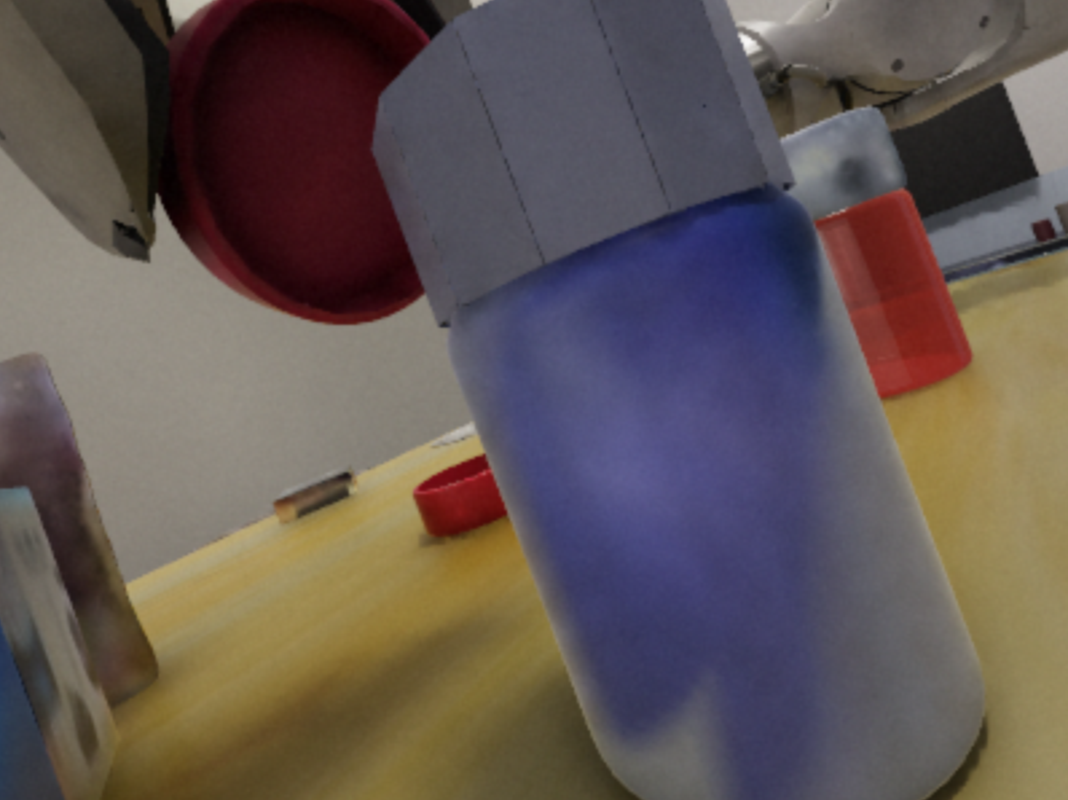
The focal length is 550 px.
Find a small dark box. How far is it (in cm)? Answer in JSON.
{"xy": [291, 497], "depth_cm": 42.6}
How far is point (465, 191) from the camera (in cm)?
6.2
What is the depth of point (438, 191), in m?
0.064
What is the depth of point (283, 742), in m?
0.113
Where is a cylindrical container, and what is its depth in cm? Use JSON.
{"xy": [771, 565], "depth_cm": 5.4}
